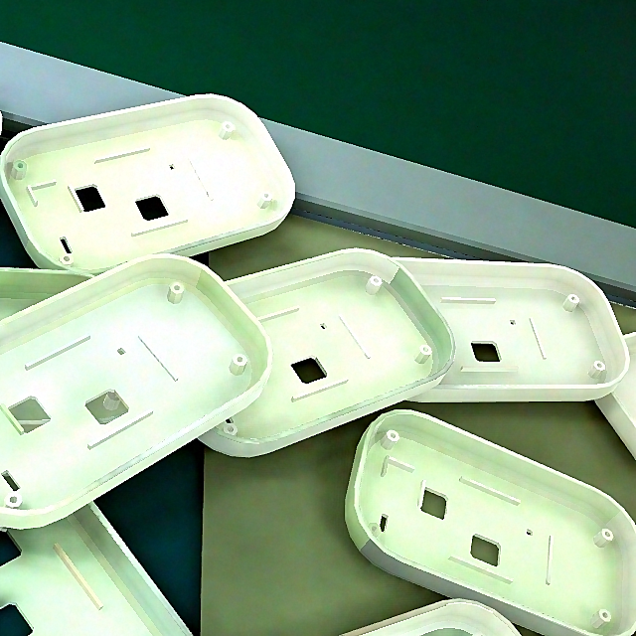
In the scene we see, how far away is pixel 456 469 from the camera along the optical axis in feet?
1.24

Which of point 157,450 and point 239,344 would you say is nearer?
point 157,450

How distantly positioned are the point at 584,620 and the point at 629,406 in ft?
0.32

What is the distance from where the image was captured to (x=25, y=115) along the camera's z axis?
15.61 inches

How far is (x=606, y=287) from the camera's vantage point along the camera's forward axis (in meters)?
0.46

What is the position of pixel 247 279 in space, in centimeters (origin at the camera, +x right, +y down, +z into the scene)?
(-2.2, -1.2, 37.1)

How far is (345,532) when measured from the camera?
0.35 metres

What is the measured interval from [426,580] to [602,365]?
116mm

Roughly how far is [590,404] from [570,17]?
0.855ft

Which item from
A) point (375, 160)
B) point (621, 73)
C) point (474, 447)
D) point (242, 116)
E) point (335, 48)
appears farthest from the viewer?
point (621, 73)

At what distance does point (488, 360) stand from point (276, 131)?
11.7 centimetres

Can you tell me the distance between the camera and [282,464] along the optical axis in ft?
1.17

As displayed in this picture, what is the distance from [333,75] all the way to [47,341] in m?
0.21

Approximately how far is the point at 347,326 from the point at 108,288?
81 millimetres

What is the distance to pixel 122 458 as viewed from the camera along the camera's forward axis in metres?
0.32

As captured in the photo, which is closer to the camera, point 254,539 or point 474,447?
point 254,539

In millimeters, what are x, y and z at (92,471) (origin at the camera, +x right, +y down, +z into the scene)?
(-59, 41, 312)

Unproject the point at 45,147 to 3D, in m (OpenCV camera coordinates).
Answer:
(-0.090, -0.056, 0.390)

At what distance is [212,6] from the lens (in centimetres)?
49.4

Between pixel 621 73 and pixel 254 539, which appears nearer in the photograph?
pixel 254 539

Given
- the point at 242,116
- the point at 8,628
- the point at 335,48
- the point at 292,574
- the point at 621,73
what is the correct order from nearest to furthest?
the point at 8,628
the point at 292,574
the point at 242,116
the point at 335,48
the point at 621,73

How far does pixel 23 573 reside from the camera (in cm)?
30.4

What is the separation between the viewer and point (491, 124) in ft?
1.70
